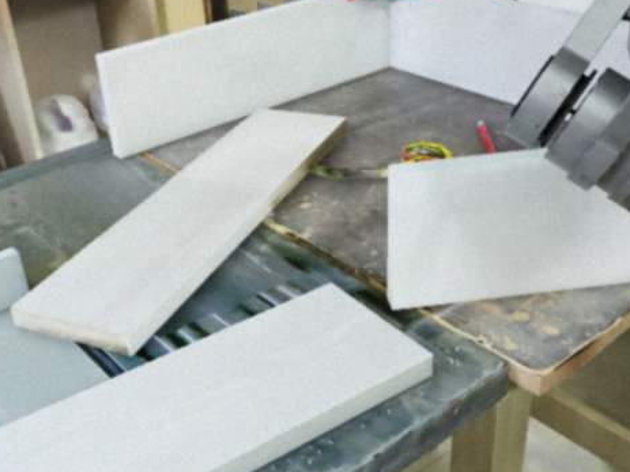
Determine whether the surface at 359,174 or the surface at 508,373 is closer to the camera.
The surface at 508,373.
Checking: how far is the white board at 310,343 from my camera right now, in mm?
Roughly 605 millimetres.
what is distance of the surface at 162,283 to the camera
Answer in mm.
Roughly 686 millimetres.
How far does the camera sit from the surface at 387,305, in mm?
Roughly 679 millimetres.
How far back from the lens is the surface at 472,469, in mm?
Roughly 769 millimetres.
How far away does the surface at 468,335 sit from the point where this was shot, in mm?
Roughly 640 millimetres.
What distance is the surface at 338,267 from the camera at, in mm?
Roughly 751 millimetres.
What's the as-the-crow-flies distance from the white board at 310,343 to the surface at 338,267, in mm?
Roughly 157 millimetres.
